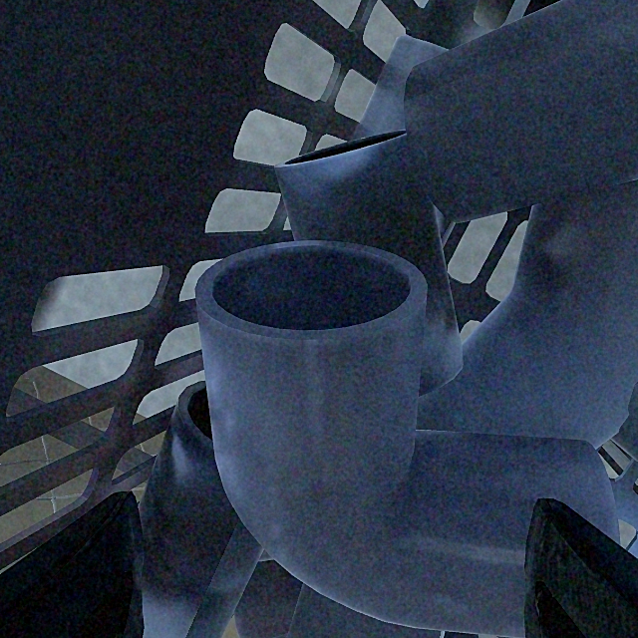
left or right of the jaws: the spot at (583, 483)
right
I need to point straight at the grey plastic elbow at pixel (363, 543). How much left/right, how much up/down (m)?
0.007 metres to the right, 0.026 metres down
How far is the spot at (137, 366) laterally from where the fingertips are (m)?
0.047 metres to the left
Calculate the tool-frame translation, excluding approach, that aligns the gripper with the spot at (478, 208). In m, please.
0.036 metres to the right, 0.033 metres up
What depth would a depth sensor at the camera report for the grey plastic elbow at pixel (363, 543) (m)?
0.127 metres
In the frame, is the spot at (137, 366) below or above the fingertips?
above
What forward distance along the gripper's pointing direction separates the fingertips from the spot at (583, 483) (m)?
0.031 metres
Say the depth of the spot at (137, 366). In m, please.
0.145 metres
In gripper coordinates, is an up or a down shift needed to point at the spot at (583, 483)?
down
